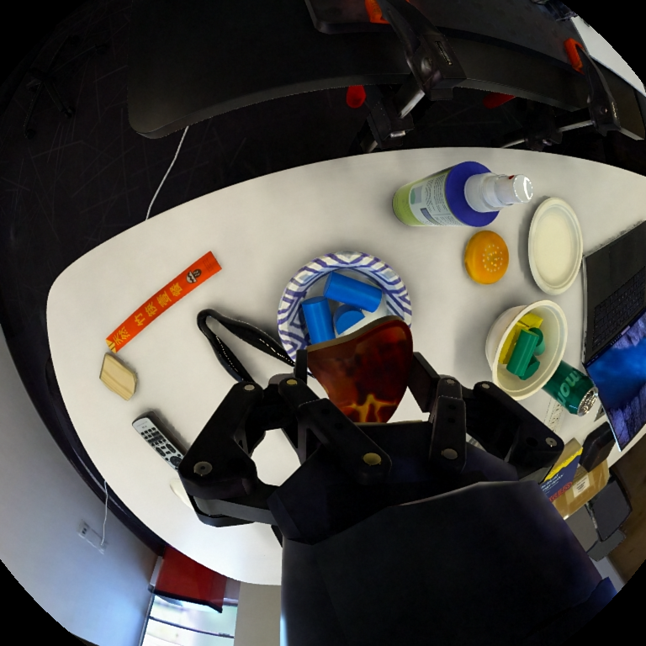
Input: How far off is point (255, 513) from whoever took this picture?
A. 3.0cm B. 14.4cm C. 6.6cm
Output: C
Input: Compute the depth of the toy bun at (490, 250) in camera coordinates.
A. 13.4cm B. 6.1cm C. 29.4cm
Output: C
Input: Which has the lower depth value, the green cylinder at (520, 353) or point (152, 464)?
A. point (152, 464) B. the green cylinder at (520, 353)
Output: B
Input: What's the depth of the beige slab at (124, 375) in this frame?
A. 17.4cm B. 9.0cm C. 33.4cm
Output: C
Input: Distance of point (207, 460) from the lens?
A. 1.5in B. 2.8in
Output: B
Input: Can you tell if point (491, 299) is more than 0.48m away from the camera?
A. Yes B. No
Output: B
